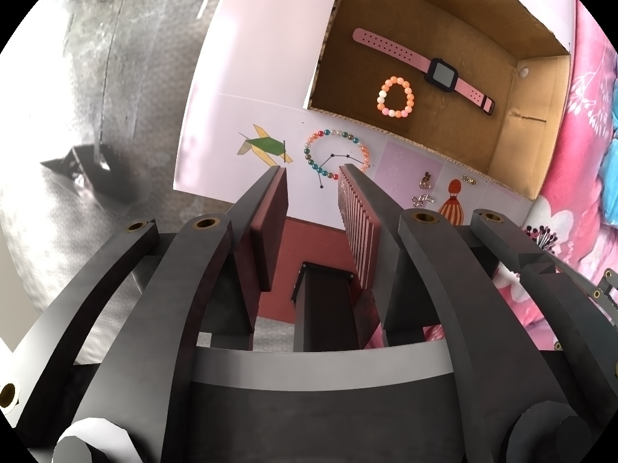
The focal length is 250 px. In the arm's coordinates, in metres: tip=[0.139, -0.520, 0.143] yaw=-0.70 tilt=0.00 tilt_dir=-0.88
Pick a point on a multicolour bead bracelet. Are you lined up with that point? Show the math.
Multicolour bead bracelet: pixel (324, 172)
Spot straight below the gripper: (310, 143)
Offset right in the picture: about 0.017 m
Offset up in the picture: about -0.039 m
Picture right, in the arm's axes = (cos(yaw), sin(yaw)) = (cos(-0.70), sin(-0.70)) = (0.765, -0.644)
Picture up, in the arm's axes = (-sin(yaw), cos(yaw)) = (0.644, 0.765)
Move = offset right * picture right + offset up * picture up = 0.017 * (0.765, -0.644) + (-0.039) * (0.644, 0.765) = (-0.012, -0.041) m
Target = tip + move = (0.139, -0.520) + (-0.012, -0.041) = (0.127, -0.561) m
Distance to move = sqrt((-0.012)^2 + (-0.041)^2) = 0.043 m
Lined up (within 0.02 m)? 0.043 >= 0.02, so no
